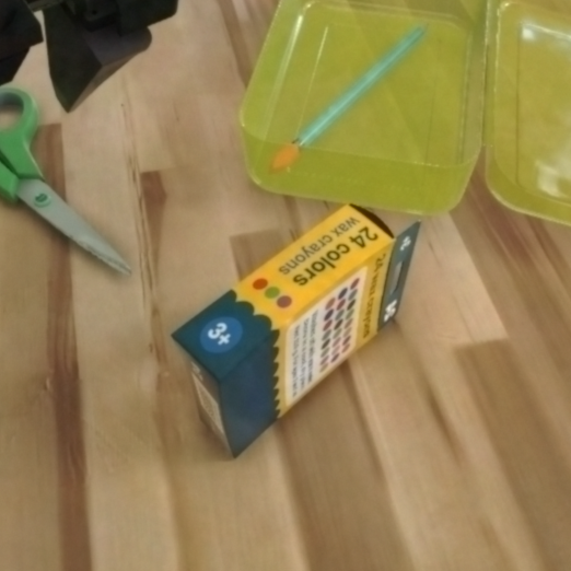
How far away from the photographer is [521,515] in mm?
257

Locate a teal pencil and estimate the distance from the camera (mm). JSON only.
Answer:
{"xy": [352, 91], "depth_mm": 427}

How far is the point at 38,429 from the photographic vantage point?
11.42 inches

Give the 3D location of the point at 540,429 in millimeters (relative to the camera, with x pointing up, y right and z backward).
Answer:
(-70, 125, -284)

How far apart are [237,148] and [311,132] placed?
4.8 centimetres

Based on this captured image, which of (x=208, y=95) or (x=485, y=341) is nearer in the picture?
(x=485, y=341)

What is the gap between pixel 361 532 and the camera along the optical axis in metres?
0.26

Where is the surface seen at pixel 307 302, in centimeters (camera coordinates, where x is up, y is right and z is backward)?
(-0.8, 0.9, -24.1)

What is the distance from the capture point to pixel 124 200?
383 mm

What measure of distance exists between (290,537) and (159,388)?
9.9 centimetres

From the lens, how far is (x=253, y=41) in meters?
0.48

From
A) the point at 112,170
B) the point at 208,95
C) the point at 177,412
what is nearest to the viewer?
the point at 177,412

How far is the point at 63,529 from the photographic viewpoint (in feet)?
0.85

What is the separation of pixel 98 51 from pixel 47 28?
4.2 cm

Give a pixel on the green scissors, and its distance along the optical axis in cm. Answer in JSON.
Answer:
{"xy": [38, 199], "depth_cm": 37.0}

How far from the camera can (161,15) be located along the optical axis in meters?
0.29

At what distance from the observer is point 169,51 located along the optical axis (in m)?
0.47

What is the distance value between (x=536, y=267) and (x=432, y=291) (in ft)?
0.21

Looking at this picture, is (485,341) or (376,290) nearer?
(376,290)
